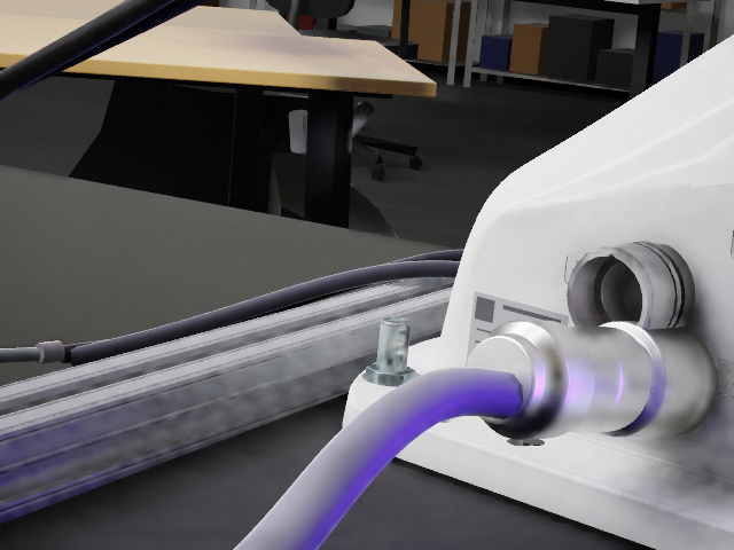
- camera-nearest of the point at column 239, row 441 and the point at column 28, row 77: the point at column 28, row 77
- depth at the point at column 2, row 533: 38.6 cm
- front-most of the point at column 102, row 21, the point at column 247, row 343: the point at column 102, row 21
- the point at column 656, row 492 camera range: 41.2 cm
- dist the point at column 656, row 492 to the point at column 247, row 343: 13.3 cm
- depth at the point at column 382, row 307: 53.8 cm
